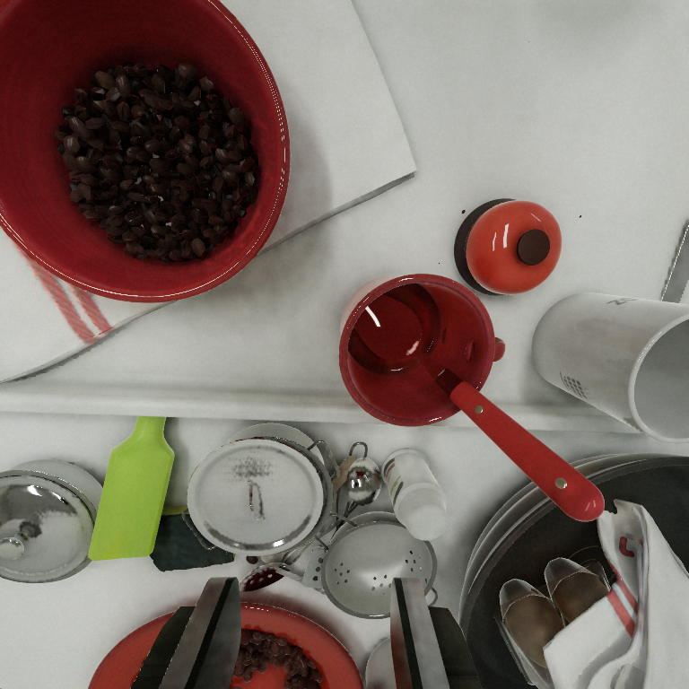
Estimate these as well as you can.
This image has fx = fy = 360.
Input: i need the depth for the small steel bowl seen at (367,543)
(in metres) Leave out the unit.
Output: 0.325
Input: i need the depth for the small steel ladle seen at (369,487)
(in metres) Leave out the unit.
Output: 0.291
Input: i need the depth for the dark beans seen at (141,155)
(in metres) Leave out the unit.
Output: 0.222
Input: i need the depth for pixel (292,456)
(in metres) Leave out the unit.
Output: 0.264
Input: i need the depth for pixel (163,110)
(in metres) Leave out the unit.
Output: 0.223
Input: i need the depth for pixel (115,388)
(in metres) Leave out the unit.
Output: 0.267
